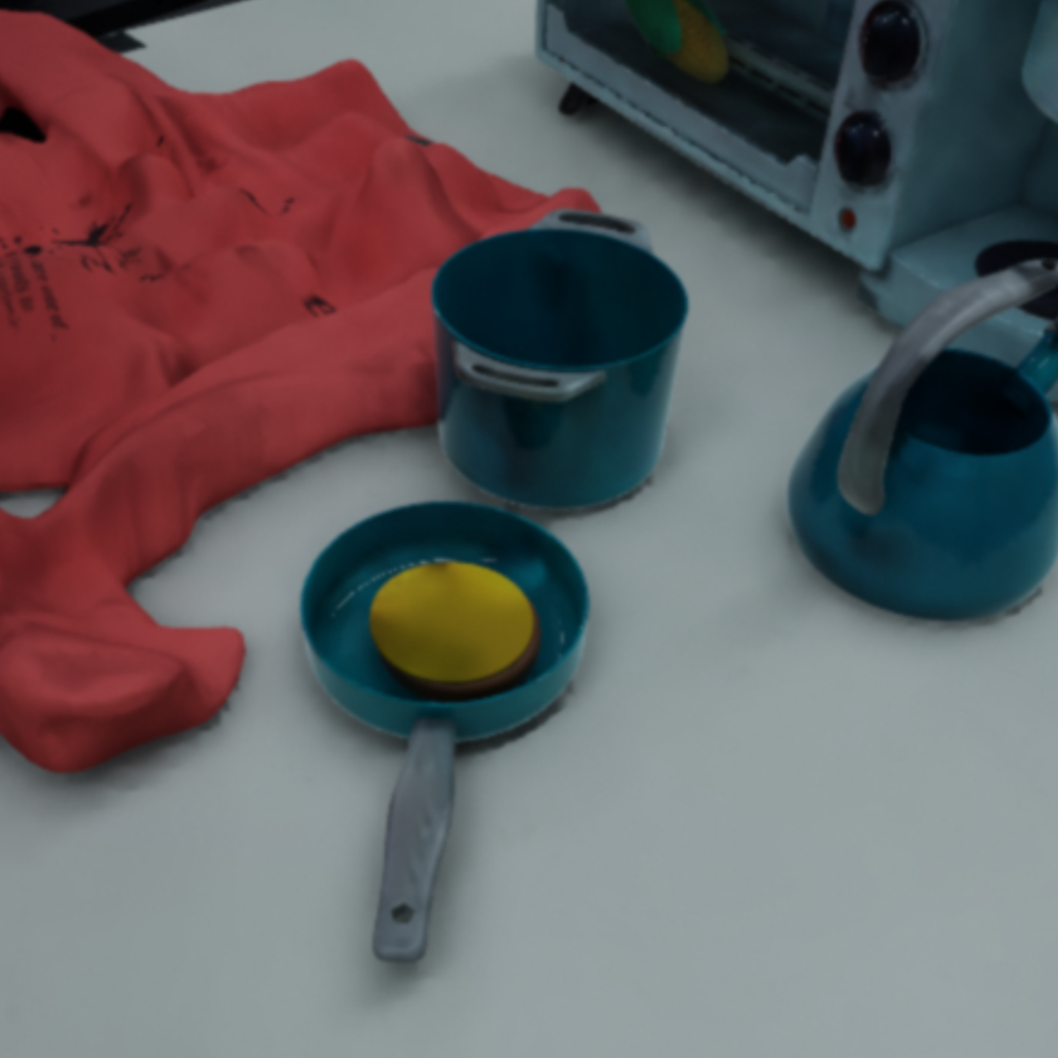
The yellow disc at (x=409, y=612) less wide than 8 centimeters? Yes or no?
Yes
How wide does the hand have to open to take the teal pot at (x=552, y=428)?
Roughly 10.6 centimeters
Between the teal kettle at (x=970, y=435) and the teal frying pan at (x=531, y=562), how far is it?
Roughly 23.1 centimeters
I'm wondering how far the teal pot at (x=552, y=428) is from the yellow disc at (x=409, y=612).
Roughly 10.2 centimeters
